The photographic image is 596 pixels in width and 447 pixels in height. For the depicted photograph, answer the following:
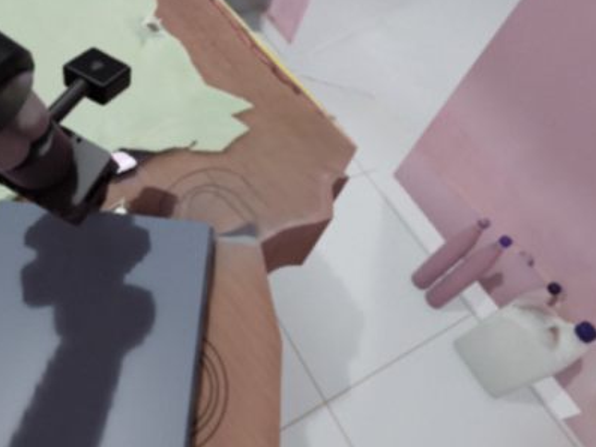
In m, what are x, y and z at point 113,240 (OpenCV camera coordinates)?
(-0.194, 0.018, 0.490)

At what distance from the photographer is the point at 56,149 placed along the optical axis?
1.161 ft

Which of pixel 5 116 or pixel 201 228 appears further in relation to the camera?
pixel 201 228

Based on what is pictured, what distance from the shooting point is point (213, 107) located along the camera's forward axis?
2.315 ft

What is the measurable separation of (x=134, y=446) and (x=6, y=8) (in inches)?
26.46

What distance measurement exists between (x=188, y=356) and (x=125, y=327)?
66 mm

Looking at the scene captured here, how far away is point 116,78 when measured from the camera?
0.400 metres

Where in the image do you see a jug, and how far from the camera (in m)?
[509, 353], 1.264 m

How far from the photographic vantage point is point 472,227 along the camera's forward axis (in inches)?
50.92

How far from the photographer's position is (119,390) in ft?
1.341

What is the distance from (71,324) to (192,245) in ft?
0.464

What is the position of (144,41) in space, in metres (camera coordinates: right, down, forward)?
(-0.247, -0.293, 0.749)

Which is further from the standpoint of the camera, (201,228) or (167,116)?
(167,116)

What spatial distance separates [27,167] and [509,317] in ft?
3.910

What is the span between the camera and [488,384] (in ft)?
4.439

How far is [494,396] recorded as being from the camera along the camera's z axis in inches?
53.31

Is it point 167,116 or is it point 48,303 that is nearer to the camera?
point 48,303

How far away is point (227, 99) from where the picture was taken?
72.3cm

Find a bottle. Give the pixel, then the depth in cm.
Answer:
(439,269), 141.1 cm
